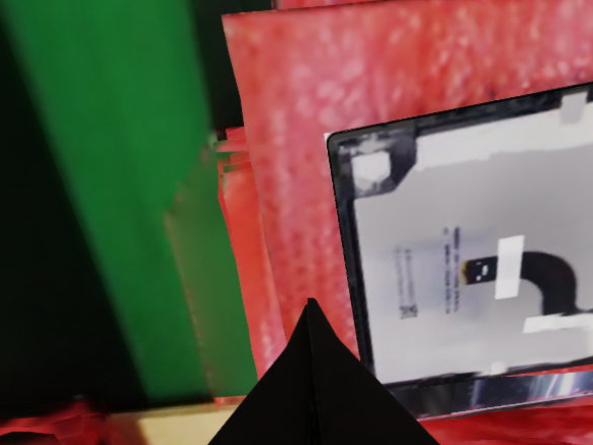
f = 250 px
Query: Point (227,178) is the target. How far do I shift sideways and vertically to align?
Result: left: 4.0 cm; up: 5.1 cm
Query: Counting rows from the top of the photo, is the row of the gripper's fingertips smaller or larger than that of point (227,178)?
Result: larger
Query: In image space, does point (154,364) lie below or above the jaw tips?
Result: below
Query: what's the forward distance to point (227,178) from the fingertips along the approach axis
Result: approx. 3.1 cm
